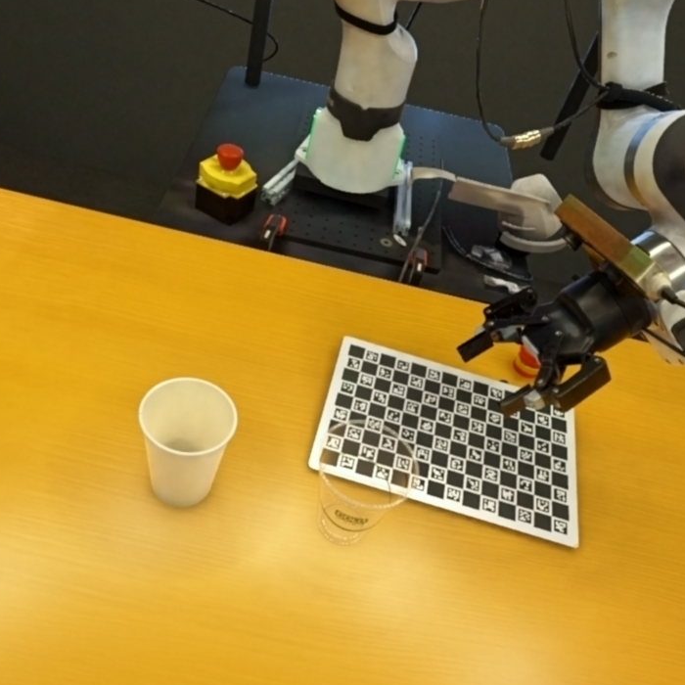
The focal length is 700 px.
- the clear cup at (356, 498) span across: 9.0cm
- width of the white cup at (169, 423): 8.2cm
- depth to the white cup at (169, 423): 69.1cm
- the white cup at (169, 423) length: 12.4cm
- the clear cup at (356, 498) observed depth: 72.3cm
